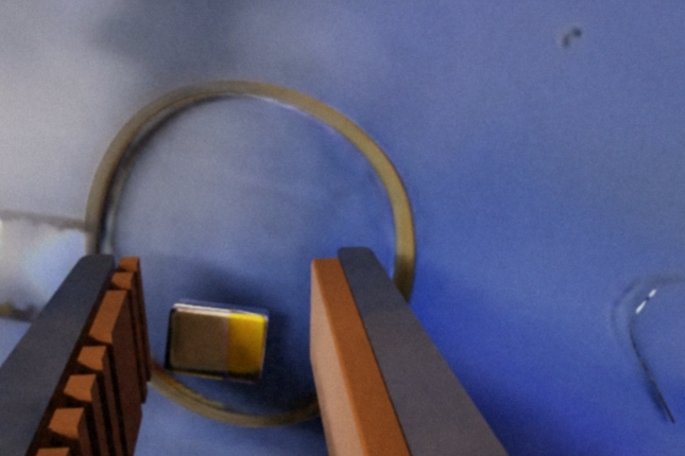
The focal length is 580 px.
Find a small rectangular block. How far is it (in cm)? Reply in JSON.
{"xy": [222, 343], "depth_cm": 7.5}
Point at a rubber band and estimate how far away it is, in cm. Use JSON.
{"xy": [347, 127], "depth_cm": 7.8}
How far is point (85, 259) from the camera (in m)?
0.067
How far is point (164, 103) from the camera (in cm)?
7.9
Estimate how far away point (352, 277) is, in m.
0.062
